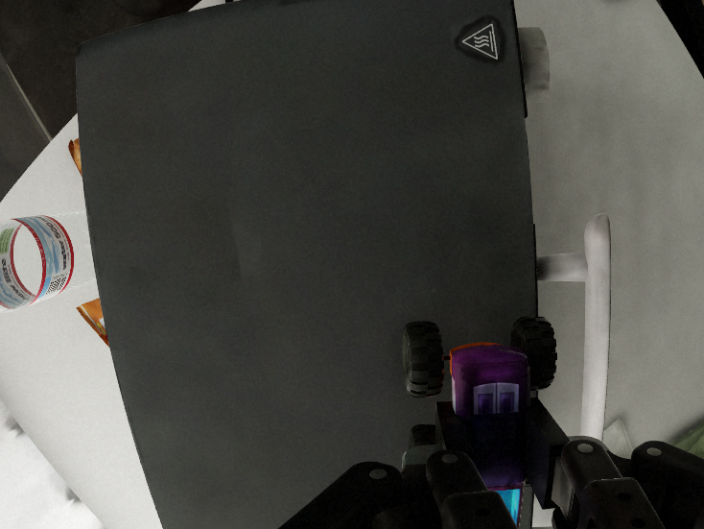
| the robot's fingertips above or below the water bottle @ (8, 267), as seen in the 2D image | Below |
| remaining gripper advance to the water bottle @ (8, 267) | 3.5 in |
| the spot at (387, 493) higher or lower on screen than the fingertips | Lower |
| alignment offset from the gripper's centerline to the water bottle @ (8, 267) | Left 10.4 in, up 1.8 in |
